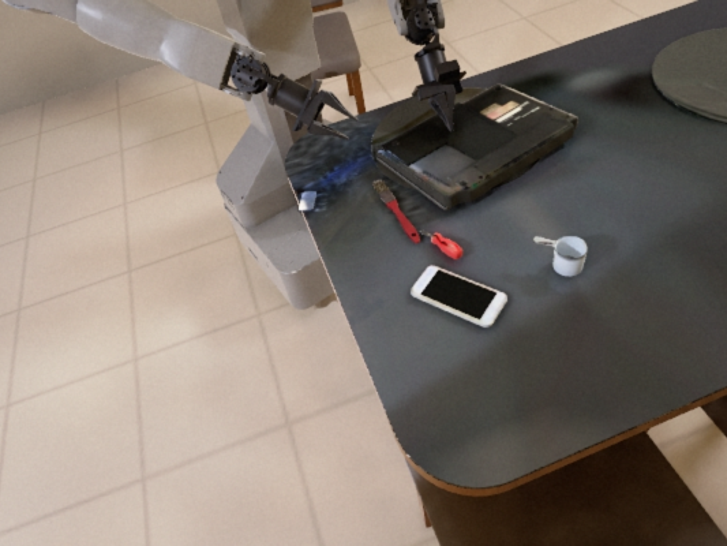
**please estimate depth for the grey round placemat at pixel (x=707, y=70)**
~122 centimeters

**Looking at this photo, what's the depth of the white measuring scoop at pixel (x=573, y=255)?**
~94 centimeters

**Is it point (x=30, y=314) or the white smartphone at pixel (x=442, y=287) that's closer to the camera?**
The white smartphone at pixel (x=442, y=287)

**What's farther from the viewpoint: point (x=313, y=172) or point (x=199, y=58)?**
Point (x=313, y=172)

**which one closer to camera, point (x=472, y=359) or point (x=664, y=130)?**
Point (x=472, y=359)

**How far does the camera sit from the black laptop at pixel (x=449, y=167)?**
~108 centimeters

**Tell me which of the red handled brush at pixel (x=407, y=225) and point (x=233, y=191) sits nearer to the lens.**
The red handled brush at pixel (x=407, y=225)

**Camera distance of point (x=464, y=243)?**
~100 centimeters

